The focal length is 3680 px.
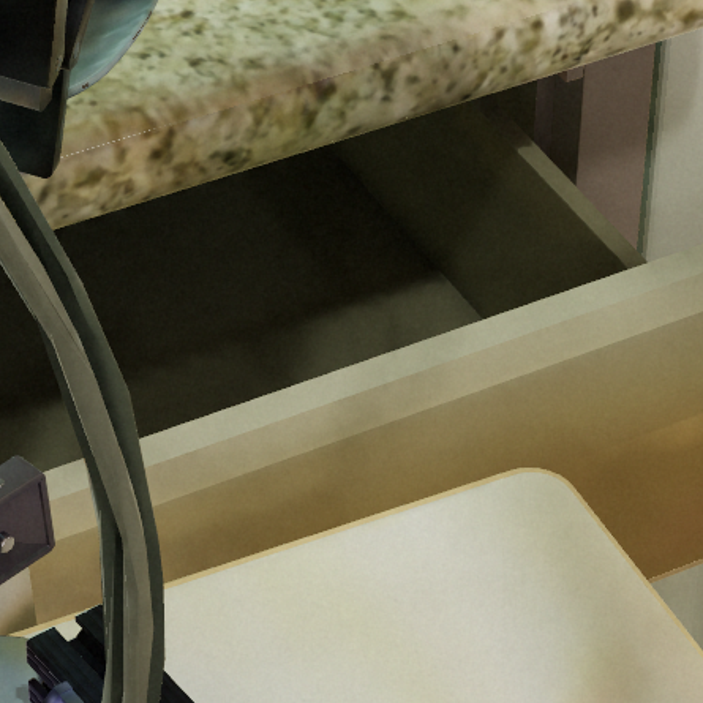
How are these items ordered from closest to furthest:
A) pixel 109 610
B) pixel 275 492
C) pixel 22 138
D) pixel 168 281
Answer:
pixel 109 610 < pixel 22 138 < pixel 275 492 < pixel 168 281

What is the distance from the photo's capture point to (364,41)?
119.9 cm

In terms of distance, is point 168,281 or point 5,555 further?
point 168,281

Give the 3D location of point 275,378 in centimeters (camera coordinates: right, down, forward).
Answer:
(-2.7, 1.0, 132.7)

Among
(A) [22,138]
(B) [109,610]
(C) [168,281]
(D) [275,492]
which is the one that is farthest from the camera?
(C) [168,281]

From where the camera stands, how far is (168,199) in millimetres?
1405

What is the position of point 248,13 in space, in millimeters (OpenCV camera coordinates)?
(-34, -111, 1209)

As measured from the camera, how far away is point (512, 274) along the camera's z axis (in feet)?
4.331

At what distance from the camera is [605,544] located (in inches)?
41.97

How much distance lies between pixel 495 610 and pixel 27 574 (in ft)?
0.436

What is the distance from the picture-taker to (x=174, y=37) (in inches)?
47.18

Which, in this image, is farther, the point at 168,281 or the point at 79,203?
the point at 168,281

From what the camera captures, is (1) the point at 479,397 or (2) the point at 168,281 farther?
(2) the point at 168,281

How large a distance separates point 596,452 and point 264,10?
0.599 ft

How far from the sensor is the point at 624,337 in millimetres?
1189

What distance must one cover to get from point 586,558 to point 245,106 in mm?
209

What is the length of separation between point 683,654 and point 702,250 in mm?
213

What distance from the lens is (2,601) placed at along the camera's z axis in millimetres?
1028

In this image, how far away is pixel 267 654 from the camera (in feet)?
3.377

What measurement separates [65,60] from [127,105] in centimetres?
19.2

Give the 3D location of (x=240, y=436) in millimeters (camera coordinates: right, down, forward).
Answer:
(-34, 26, 1135)

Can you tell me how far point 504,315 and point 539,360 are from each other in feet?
0.061

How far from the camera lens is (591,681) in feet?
3.359
